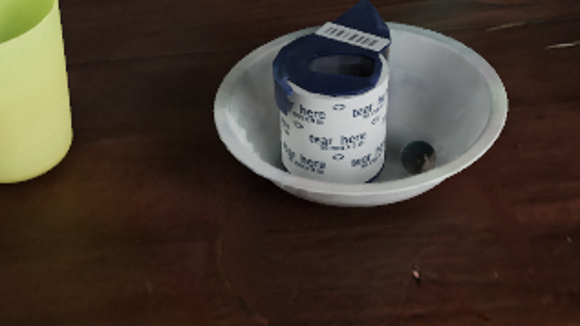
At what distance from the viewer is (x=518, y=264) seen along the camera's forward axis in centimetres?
39.4

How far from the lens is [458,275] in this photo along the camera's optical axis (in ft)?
1.282

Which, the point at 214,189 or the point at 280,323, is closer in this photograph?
the point at 280,323

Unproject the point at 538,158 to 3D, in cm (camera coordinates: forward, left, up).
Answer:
(44.8, -12.1, 0.2)

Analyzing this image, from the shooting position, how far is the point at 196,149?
0.466 metres

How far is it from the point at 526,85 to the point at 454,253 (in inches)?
5.32

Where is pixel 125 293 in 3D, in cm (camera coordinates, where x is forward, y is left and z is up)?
(39.1, 7.1, -5.7)

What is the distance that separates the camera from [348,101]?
39.8 centimetres

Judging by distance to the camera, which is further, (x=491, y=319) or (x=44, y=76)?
(x=44, y=76)

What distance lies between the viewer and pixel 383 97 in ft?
1.351

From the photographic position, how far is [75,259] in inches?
16.10

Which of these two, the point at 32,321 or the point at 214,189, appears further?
the point at 214,189

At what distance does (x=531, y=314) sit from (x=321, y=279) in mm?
88

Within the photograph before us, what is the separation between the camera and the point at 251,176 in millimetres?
447

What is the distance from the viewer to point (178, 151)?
0.466 m

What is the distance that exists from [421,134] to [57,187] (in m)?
0.183

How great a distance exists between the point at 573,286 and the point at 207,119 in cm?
20.5

